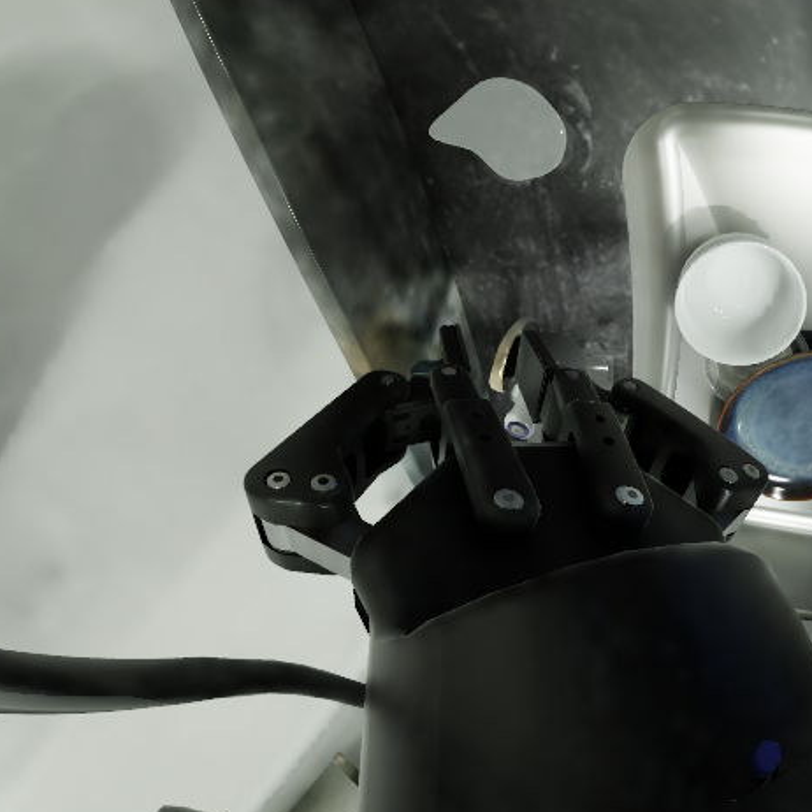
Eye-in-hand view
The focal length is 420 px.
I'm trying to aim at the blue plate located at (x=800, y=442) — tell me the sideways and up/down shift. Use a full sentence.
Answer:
In the plane perpendicular to the gripper's axis, the tool must move to align with the blue plate located at (x=800, y=442) by 40.6 centimetres right and 13.6 centimetres down.
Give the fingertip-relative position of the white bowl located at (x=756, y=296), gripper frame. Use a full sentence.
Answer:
In the end effector's own frame, reaching the white bowl located at (x=756, y=296) takes a move of 27.1 centimetres right, 0.7 centimetres up and 12.2 centimetres forward.
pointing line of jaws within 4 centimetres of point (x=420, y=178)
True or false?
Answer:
False
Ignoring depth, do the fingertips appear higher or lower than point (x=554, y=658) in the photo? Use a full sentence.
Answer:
In the photo, the fingertips appear higher than point (x=554, y=658).
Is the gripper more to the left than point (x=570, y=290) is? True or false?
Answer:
True
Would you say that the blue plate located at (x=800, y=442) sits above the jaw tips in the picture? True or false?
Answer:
False.
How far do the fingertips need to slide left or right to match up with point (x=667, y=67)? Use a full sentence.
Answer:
Seen from the wrist camera, point (x=667, y=67) is offset from the fingertips by 7.9 centimetres right.
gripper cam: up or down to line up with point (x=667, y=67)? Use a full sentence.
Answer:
To aim directly at point (x=667, y=67), the end effector must shift, in its own camera frame, up.
